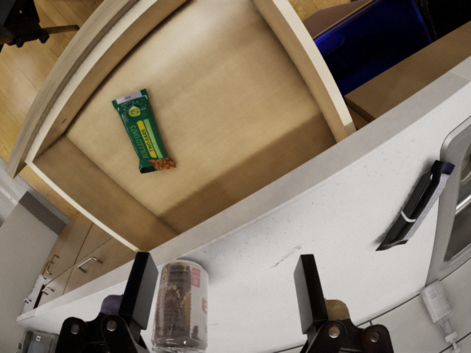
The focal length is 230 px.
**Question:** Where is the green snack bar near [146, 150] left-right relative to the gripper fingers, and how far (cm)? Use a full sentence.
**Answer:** The lateral shift required before the jaws line up with the green snack bar near [146, 150] is 12.0 centimetres to the left.

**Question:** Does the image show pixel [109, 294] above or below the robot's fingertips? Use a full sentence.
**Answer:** In the image, pixel [109, 294] is below the robot's fingertips.

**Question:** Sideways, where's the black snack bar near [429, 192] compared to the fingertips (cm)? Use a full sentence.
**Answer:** Lining my fingers up with the black snack bar near [429, 192] takes a sideways move of 21.2 centimetres to the right.

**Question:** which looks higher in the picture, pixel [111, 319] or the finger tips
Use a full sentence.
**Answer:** In the picture, the finger tips appear higher than pixel [111, 319].

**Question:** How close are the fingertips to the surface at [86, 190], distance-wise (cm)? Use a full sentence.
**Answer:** The separation between the fingertips and the surface at [86, 190] measures 28.6 centimetres.

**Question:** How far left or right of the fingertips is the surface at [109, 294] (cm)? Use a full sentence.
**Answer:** The lateral move that lines the hand up with the surface at [109, 294] is 20.6 centimetres to the left.

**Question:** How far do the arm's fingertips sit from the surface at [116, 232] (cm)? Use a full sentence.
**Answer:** The surface at [116, 232] is located 26.4 centimetres from the end effector's fingertips.

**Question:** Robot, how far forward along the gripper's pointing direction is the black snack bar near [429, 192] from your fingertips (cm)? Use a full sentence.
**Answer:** In the gripper's forward direction, the gap from the tips to the black snack bar near [429, 192] measures 6.3 centimetres.

